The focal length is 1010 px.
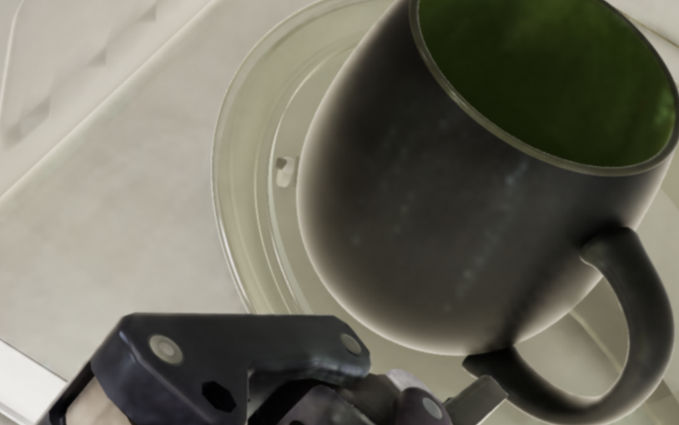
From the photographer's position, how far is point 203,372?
0.478 feet

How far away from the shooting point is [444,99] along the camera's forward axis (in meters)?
0.27

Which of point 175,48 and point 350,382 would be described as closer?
point 350,382

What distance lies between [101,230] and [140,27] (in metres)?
0.08

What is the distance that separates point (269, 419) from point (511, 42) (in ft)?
0.67

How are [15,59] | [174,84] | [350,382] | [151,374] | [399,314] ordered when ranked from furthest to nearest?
[174,84], [399,314], [15,59], [350,382], [151,374]

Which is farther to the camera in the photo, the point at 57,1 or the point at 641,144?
the point at 641,144

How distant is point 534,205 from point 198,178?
141 mm

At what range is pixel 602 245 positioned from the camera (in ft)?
0.91

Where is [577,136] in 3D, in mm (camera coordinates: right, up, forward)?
(84, 27, 356)

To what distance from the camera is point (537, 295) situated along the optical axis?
294mm

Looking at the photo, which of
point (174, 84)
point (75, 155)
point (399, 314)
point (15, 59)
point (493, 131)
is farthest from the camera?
point (174, 84)

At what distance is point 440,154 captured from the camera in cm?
27.0

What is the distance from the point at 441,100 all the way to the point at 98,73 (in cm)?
13.5

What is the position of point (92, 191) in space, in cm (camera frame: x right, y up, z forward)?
(-8.4, 0.7, 34.5)

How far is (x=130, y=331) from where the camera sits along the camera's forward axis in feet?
0.47

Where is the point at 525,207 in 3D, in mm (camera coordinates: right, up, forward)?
(50, 1, 269)

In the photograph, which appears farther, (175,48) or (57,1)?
(175,48)

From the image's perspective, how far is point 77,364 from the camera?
0.30 m

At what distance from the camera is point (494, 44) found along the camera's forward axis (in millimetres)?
352

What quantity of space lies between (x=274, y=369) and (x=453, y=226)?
0.12 m

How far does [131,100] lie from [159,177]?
0.04 metres

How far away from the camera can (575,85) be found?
1.140 ft
